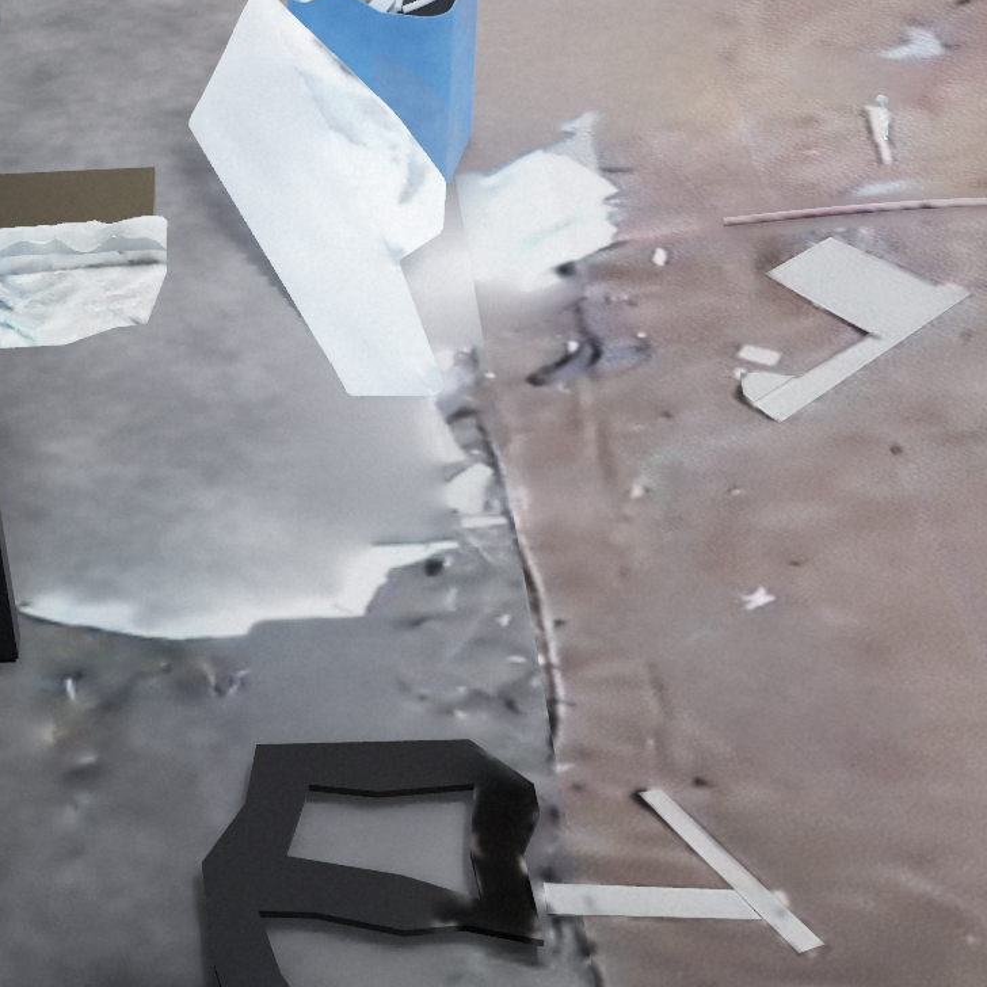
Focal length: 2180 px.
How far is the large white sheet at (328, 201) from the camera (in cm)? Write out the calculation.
True size ≈ 31.7 cm
Edges: (259, 243), (420, 147)
Apparent size = √((420 - 259)² + (243 - 147)²) = 187 px
Distance = focal length × true size / apparent size = 2180 × 31.7 / 187 = 369.6 cm
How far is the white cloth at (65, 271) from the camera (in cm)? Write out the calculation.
True size ≈ 16.1 cm
Edges: (61, 224), (71, 342)
Apparent size = √((71 - 61)² + (342 - 224)²) = 118 px
Distance = focal length × true size / apparent size = 2180 × 16.1 / 118 = 297.4 cm
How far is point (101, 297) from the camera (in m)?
2.798
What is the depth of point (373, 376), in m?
3.466
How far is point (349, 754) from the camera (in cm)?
280.0
